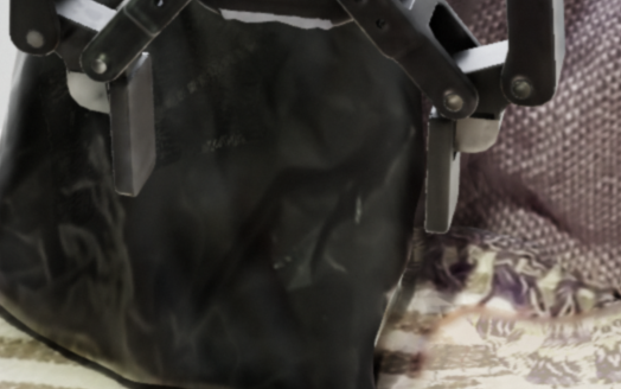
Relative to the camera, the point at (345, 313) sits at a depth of 79.7 cm.
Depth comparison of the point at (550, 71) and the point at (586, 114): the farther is the point at (586, 114).
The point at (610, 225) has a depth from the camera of 86.8 cm.
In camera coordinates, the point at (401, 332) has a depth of 86.4 cm.
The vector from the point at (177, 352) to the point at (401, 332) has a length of 12.4 cm.
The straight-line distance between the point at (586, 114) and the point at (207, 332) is 22.5 cm.
